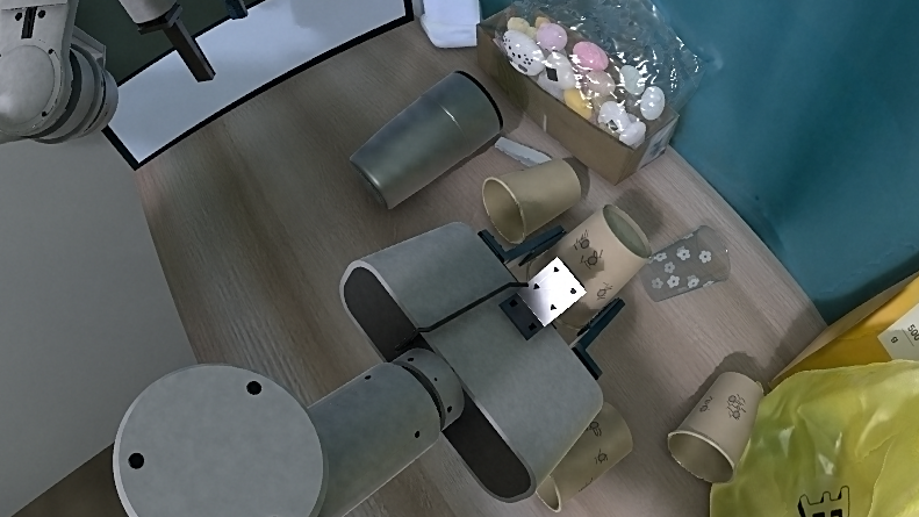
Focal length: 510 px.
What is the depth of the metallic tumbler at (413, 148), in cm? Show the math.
Physical span ≈ 16.5 cm
Opposite edges: (363, 186), (489, 92)
Span in the image = sqrt((489 - 363)^2 + (186 - 92)^2) = 157 px
Depth = focal length * physical span / span in the image = 510 * 16.5 / 157 = 53.6 cm
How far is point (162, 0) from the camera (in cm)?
33.1
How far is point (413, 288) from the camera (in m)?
0.276
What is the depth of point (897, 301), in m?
0.278
